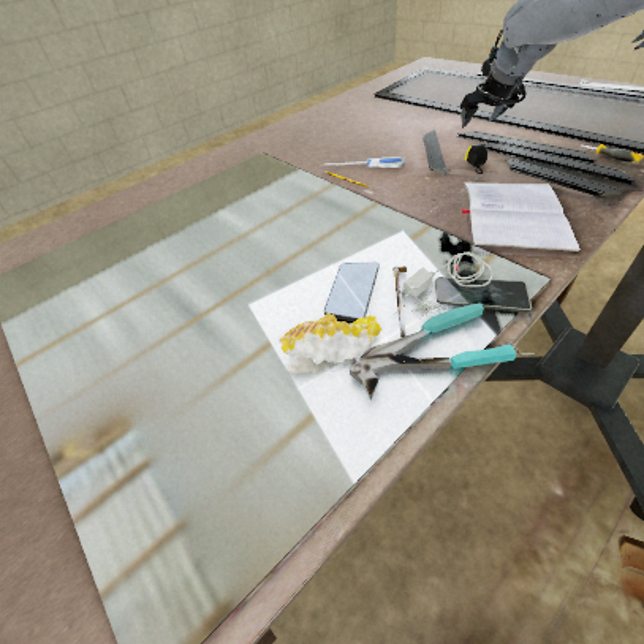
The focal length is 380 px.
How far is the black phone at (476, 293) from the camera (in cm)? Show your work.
True size ≈ 17.5 cm
Edge pixels: (435, 292), (529, 296)
Size in the image = √((529 − 435)² + (296 − 292)²) = 94 px
Distance = focal length × true size / size in the image = 380 × 17.5 / 94 = 70.7 cm
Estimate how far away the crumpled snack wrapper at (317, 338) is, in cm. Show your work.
True size ≈ 17.5 cm
Edge pixels: (280, 338), (374, 338)
Size in the image = 374 − 280 = 94 px
Distance = focal length × true size / size in the image = 380 × 17.5 / 94 = 70.7 cm
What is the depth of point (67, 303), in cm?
88.5
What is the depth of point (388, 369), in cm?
66.0
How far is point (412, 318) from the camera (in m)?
0.738
